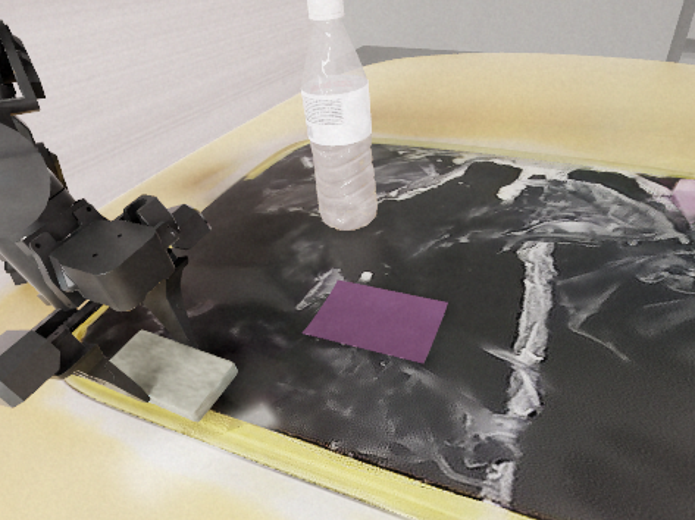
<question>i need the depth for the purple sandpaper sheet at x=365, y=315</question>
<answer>The purple sandpaper sheet sits about 45.3 cm away.</answer>
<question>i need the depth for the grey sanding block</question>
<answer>The grey sanding block sits about 38.9 cm away.</answer>
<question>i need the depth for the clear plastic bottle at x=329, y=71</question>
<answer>The clear plastic bottle at x=329, y=71 sits about 45.9 cm away.</answer>
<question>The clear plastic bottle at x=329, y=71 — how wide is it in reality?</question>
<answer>Around 6.3 cm across.</answer>
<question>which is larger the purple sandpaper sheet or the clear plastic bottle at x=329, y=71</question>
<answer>the clear plastic bottle</answer>
